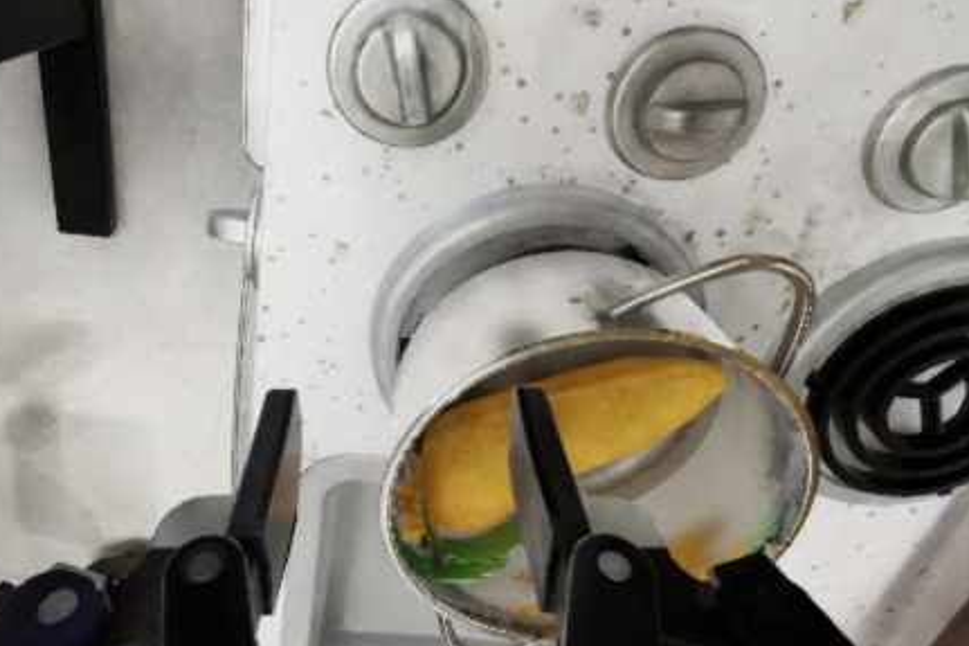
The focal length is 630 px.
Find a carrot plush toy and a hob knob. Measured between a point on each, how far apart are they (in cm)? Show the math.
Carrot plush toy: at (455, 489), depth: about 20.8 cm
Hob knob: at (392, 61), depth: about 19.6 cm
Offset in the image plane: about 14.0 cm
Depth offset = 20.8 - 19.6 = 1.2 cm
Distance = sqrt(offset in the image plane^2 + depth offset^2) = sqrt(14.0^2 + 1.2^2) = 14.1 cm
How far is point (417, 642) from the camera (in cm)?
44.0
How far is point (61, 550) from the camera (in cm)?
112.8
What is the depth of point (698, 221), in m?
0.235
